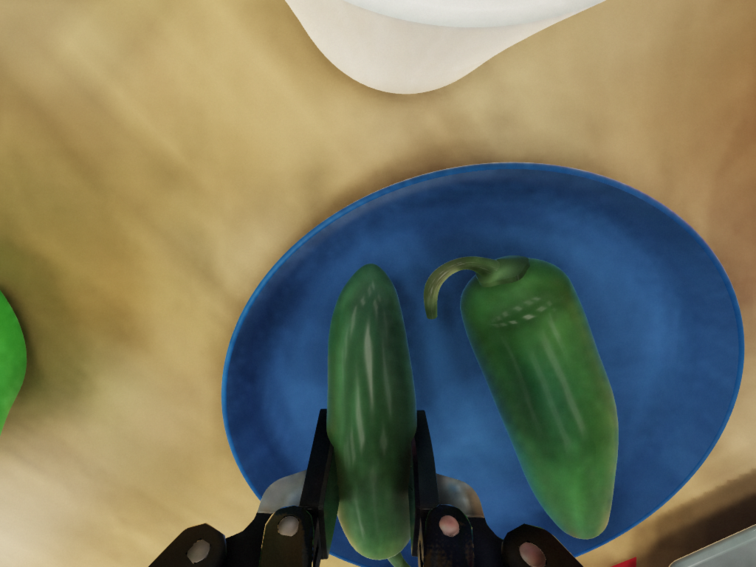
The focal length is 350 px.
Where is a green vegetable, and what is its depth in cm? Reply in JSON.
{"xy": [369, 338], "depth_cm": 10.1}
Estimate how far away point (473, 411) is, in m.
0.150
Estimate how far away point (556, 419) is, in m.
0.106
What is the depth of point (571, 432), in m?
0.107
